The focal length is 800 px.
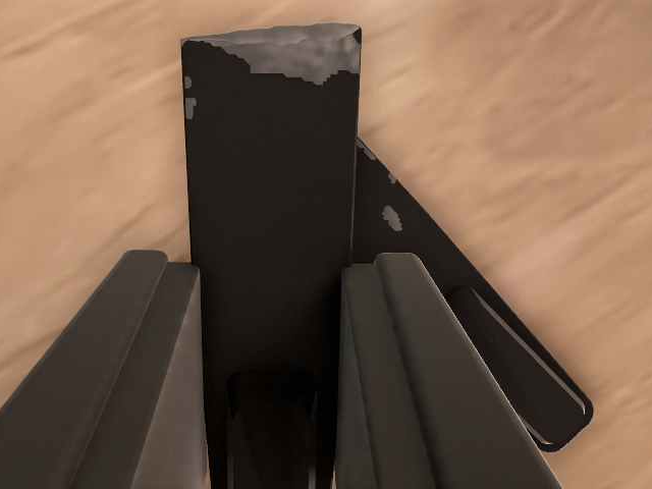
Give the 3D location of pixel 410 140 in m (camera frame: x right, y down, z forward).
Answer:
(0.011, -0.014, 0.104)

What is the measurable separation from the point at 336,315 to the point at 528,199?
4.6 centimetres

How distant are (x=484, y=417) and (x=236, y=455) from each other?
3.5 centimetres

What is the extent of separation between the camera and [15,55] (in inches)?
3.75

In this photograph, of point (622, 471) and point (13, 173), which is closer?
point (13, 173)

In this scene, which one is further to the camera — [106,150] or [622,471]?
[622,471]

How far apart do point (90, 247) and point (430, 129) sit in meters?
0.046

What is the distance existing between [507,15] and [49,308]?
0.070 m

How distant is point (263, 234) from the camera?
0.230 feet

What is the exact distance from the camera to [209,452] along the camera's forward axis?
7.7 centimetres

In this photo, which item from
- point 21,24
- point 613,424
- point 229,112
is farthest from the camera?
point 613,424

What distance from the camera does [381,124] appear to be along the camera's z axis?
103 mm

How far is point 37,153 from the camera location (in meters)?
0.098

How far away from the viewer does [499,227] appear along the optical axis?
0.108 metres

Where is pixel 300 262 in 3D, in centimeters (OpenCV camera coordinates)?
(-0.2, 0.2, 7.1)

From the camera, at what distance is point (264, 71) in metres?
0.066

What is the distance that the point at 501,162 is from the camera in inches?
4.19
